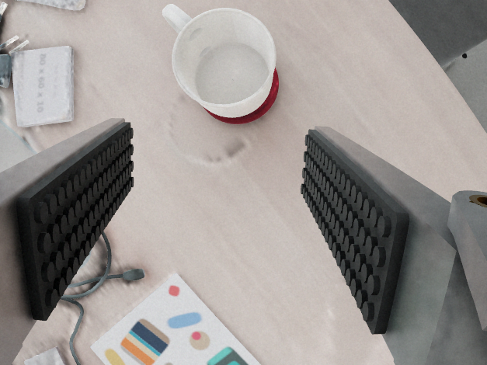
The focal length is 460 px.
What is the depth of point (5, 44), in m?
0.49
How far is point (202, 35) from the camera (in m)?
0.40
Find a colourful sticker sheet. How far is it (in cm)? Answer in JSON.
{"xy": [170, 345], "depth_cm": 50.5}
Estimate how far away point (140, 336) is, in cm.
50.8
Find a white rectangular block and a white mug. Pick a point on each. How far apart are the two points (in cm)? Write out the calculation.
White rectangular block: at (55, 88), depth ≈ 48.1 cm
White mug: at (234, 42), depth ≈ 44.8 cm
Offset across the image ≈ 20.5 cm
Depth offset = 48.1 - 44.8 = 3.3 cm
Distance = √(offset across the image² + depth offset²) = √(20.5² + 3.3²) = 20.8 cm
